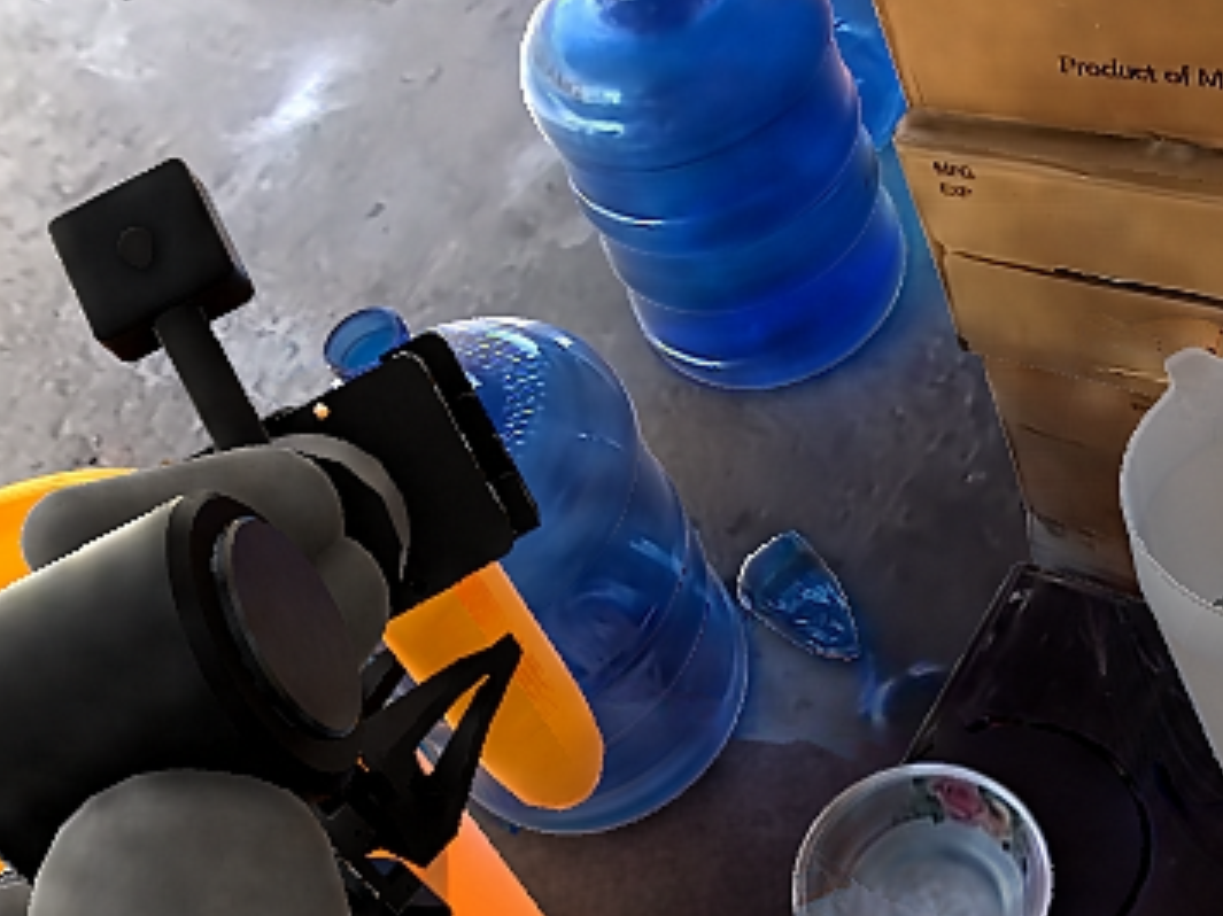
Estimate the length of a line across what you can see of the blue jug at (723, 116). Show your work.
Physical size ≈ 25.4 cm
Edges: (572, 195), (840, 56)
Size in pixels = √((840 − 572)² + (195 − 56)²) = 302 px
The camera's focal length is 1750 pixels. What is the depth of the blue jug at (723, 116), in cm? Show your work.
Depth = focal length × physical size ÷ size in pixels = 1750 × 25.4 ÷ 302 = 147.2 cm
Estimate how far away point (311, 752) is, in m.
0.323
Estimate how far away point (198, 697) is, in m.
0.305
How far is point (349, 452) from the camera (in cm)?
47.6
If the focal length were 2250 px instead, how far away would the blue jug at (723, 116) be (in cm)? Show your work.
Depth = focal length × physical size ÷ size in pixels = 2250 × 25.4 ÷ 302 = 189.2 cm
